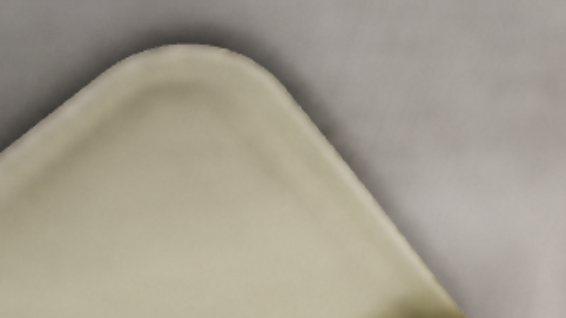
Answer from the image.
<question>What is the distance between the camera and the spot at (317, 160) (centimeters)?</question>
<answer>16.6 centimeters</answer>
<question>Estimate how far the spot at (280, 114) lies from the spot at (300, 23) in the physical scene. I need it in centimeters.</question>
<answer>3.0 centimeters</answer>
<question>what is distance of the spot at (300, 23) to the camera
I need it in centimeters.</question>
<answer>16.8 centimeters</answer>
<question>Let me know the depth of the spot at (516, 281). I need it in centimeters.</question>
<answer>22.8 centimeters</answer>
